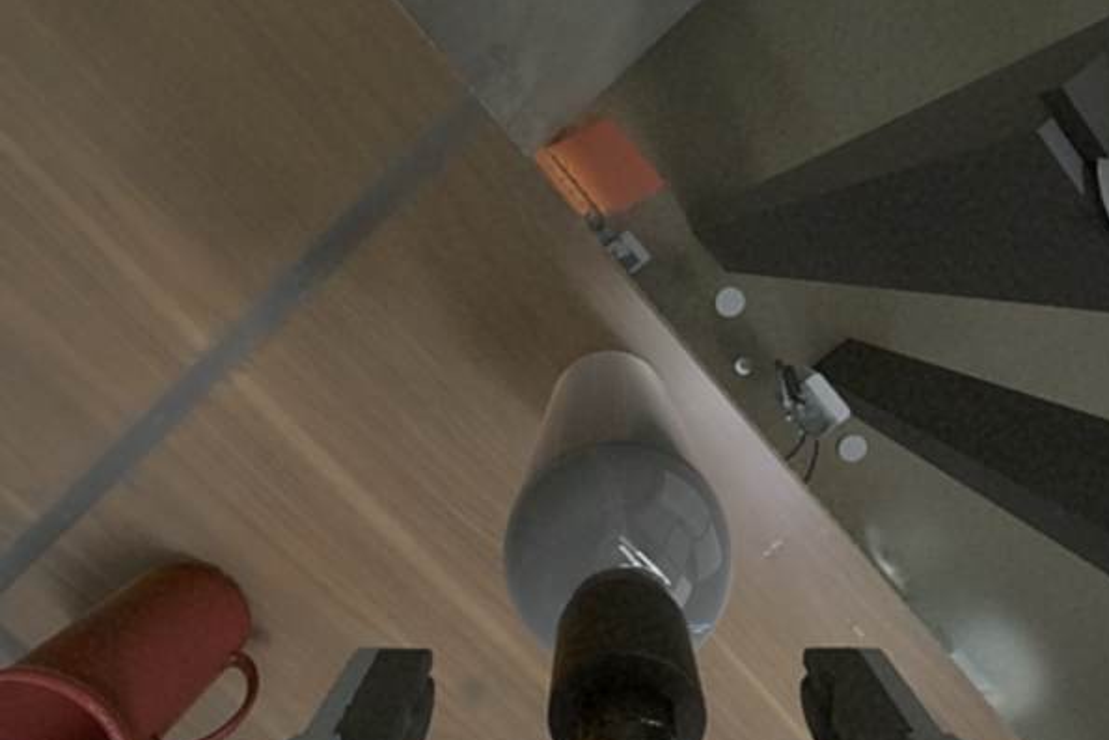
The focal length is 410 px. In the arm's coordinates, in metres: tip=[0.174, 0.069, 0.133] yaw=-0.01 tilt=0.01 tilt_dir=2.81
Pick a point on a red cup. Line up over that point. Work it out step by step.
Red cup: at (140, 690)
Spot straight below the gripper: (612, 549)
Gap right in the picture: about -0.239 m
Gap up in the picture: about -0.132 m
Picture right, in the arm's axes = (cos(yaw), sin(yaw)) = (cos(-0.01), sin(-0.01)) = (1.000, -0.010)
Picture up, in the arm's axes = (-sin(yaw), cos(yaw)) = (0.010, 1.000)
Move = gap right * picture right + gap up * picture up = -0.239 * (1.000, -0.010) + (-0.132) * (0.010, 1.000) = (-0.240, -0.130) m
Target = tip + move = (0.174, 0.069) + (-0.240, -0.130) = (-0.066, -0.061) m
Distance to move = sqrt((-0.240)^2 + (-0.130)^2) = 0.273 m
Lined up before moving (within 0.02 m)? 0.273 >= 0.02, so no
